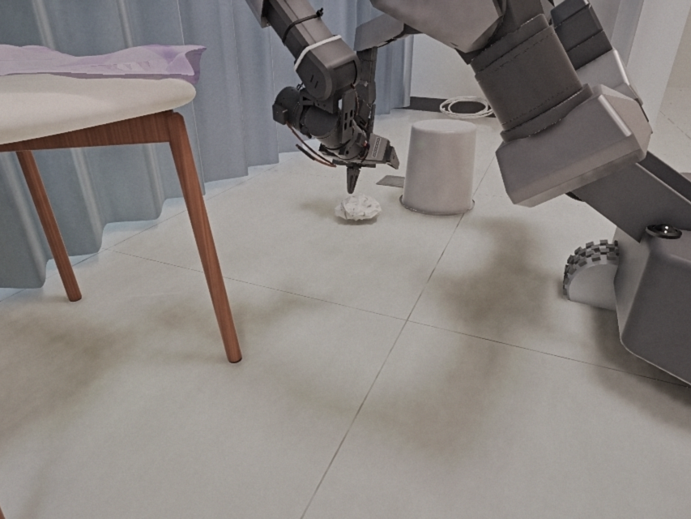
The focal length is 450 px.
Input: How much distance separates the camera from the grey trash bin at pixel [438, 171]? Give it in cm. Tell me briefly.
Output: The grey trash bin at pixel [438, 171] sits about 129.2 centimetres away.
Input: How much distance separates the camera from the purple bag at pixel [130, 60]? Give it in cm. Tell me briefly.
Output: The purple bag at pixel [130, 60] sits about 51.3 centimetres away.
Input: How much distance separates the camera from pixel [560, 369]? Give it in cm. Tell me briefly.
Output: Pixel [560, 369] sits about 74.1 centimetres away.
Input: How much distance separates the camera from the chair at pixel [10, 109]? Give it in cm. Tell me briefly.
Output: The chair at pixel [10, 109] sits about 36.1 centimetres away.
Input: How much distance separates the camera from pixel [420, 248]? Give it in cm. Tell me briefly.
Output: Pixel [420, 248] sits about 114.0 centimetres away.
